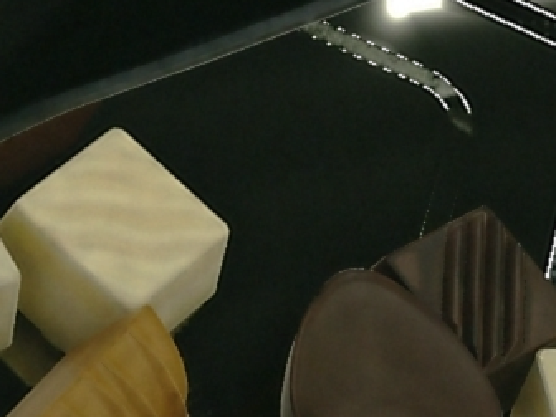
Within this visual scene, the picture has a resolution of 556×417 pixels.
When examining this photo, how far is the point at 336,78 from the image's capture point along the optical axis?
1.385 ft

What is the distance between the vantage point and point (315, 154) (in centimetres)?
41.1

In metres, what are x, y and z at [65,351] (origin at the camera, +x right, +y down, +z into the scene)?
(-0.030, 0.020, 0.374)

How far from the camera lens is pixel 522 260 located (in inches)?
15.40

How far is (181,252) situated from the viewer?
1.221 ft

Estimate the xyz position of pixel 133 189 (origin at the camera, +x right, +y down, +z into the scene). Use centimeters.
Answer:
(-2.0, -0.3, 37.5)

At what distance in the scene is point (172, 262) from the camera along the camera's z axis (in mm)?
370

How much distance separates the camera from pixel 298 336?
1.206ft

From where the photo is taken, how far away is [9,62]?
10.64 inches

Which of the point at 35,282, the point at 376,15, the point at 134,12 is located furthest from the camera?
the point at 376,15

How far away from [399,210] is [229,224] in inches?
1.15

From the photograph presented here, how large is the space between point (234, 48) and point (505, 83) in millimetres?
179

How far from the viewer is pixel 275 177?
406mm

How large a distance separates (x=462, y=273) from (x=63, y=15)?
13.1 cm

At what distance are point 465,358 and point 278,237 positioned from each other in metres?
0.039

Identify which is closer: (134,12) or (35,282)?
(134,12)

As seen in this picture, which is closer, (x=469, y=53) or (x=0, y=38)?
(x=0, y=38)

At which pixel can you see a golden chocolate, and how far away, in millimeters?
(121, 376), 349 millimeters
